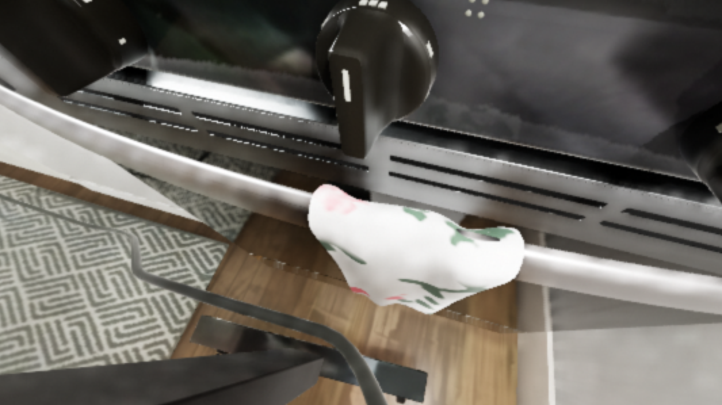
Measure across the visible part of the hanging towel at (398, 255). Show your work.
Actual span ≈ 11.1 cm
Edge pixels: (315, 236), (508, 281)
Span in the image = √((508 − 315)² + (281 − 236)²) = 198 px
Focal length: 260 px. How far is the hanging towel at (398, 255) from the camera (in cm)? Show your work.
Distance from the camera = focal length × actual span ÷ span in the image = 260 × 11.1 ÷ 198 = 14.6 cm
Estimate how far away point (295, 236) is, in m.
0.429
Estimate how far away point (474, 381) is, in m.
0.732
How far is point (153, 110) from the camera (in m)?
0.208
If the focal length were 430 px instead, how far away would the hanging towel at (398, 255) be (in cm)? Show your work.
Distance from the camera = focal length × actual span ÷ span in the image = 430 × 11.1 ÷ 198 = 24.1 cm
